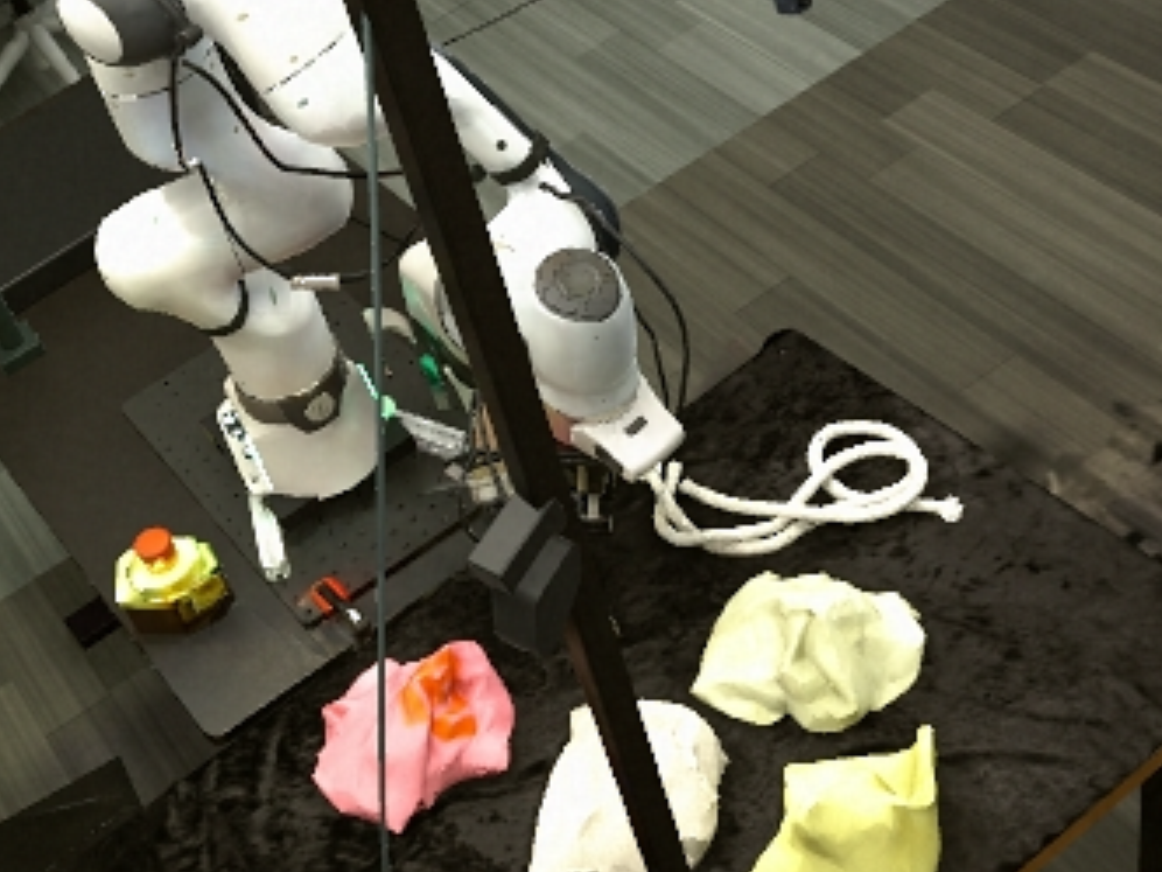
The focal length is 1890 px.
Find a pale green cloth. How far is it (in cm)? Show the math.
Position in the image: (866, 649)
Edge pixels: (714, 629), (912, 681)
Apparent size = sqrt((912 - 714)^2 + (681 - 629)^2) = 205 px
Physical size ≈ 17.7 cm
Distance from the camera = focal length * physical size / apparent size = 1890 * 17.7 / 205 = 163.2 cm
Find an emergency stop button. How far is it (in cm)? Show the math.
Position in the image: (162, 597)
Edge pixels: (143, 533), (193, 633)
Apparent size = sqrt((193 - 143)^2 + (633 - 533)^2) = 112 px
Physical size ≈ 12.2 cm
Distance from the camera = focal length * physical size / apparent size = 1890 * 12.2 / 112 = 205.9 cm
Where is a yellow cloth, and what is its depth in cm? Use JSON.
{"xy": [827, 845], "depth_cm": 149.3}
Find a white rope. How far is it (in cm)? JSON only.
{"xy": [915, 488], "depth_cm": 176.2}
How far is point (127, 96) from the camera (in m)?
1.66
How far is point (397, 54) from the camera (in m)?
0.79
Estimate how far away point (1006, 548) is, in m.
1.73
